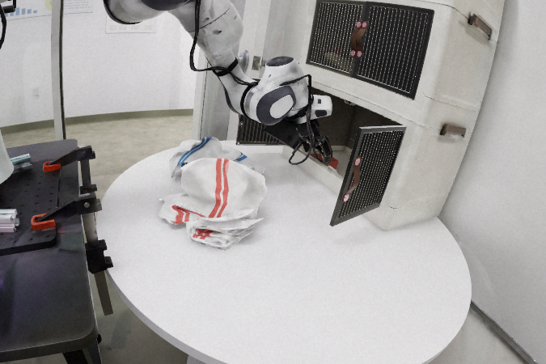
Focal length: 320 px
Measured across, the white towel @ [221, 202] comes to 15.7 centimetres.
